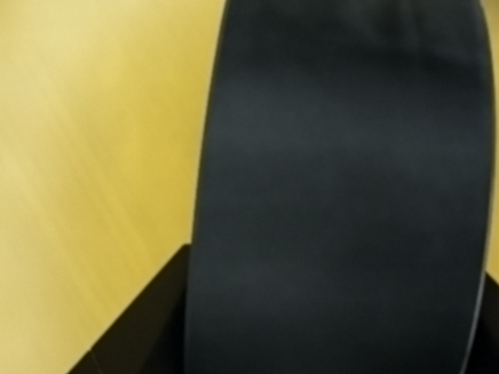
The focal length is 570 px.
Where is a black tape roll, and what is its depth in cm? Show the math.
Pixel: (317, 72)
Edge pixels: (198, 176), (493, 206)
Size in the image = √((493 - 198)² + (206 - 176)²) = 297 px
Real size ≈ 4.9 cm
Distance from the camera = focal length × real size / size in the image = 570 × 4.9 / 297 = 9.4 cm
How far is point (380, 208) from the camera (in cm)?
9.3
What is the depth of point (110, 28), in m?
0.248
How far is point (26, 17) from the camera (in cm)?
24.6
